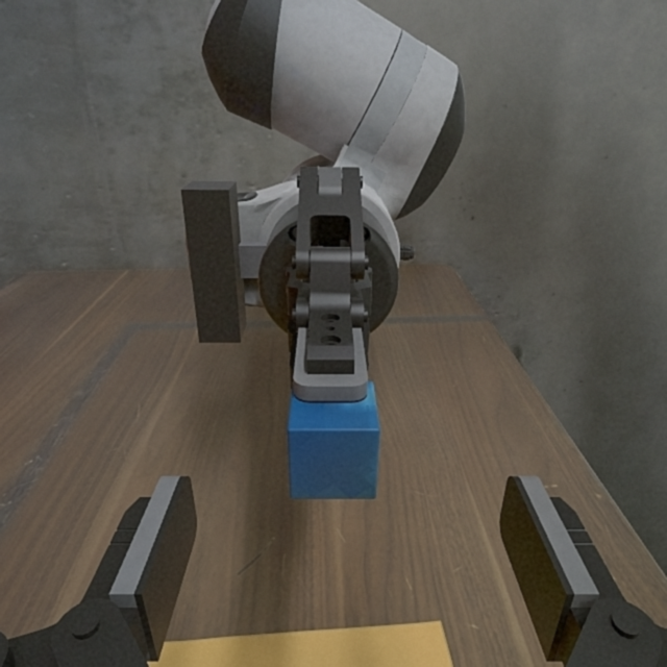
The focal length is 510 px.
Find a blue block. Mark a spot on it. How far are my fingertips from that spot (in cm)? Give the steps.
Where the fingertips would meet: pixel (348, 485), depth ≈ 14.6 cm
Blue block: pixel (349, 439), depth ≈ 13.9 cm
Forward = object depth - fingertip depth = 13.9 - 14.6 = -0.7 cm
Right of the fingertips ≈ 0.0 cm
Down from the fingertips ≈ -1.5 cm
Straight-line distance = √(forward² + right² + down²) = √((-0.7)² + 0.0² + (-1.5)²) = 1.7 cm
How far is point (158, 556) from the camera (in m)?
0.113
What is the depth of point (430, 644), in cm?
30.3
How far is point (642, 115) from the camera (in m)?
0.808
